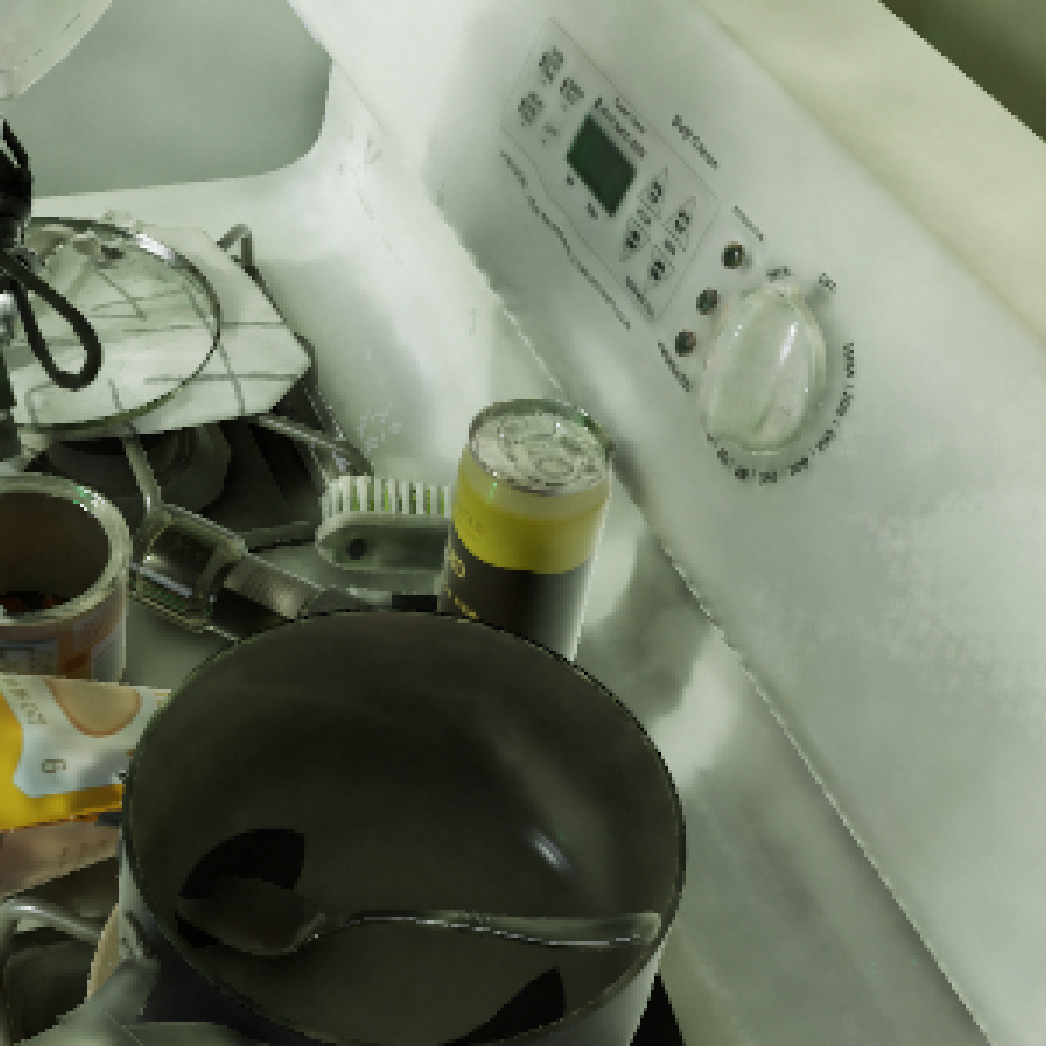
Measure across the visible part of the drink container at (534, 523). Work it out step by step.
Real size ~ 5.5 cm
Edge pixels: (451, 505), (601, 538)
Size in pixels = sqrt((601 - 451)**2 + (538 - 505)**2) = 154 px
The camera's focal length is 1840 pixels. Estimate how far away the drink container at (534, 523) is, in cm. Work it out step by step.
Distance from the camera = focal length * real size / size in pixels = 1840 * 5.5 / 154 = 65.7 cm
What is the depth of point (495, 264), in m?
0.756
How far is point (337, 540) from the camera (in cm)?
79.8
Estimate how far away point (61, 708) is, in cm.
64.7
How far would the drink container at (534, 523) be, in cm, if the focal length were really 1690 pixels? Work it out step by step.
Distance from the camera = focal length * real size / size in pixels = 1690 * 5.5 / 154 = 60.4 cm
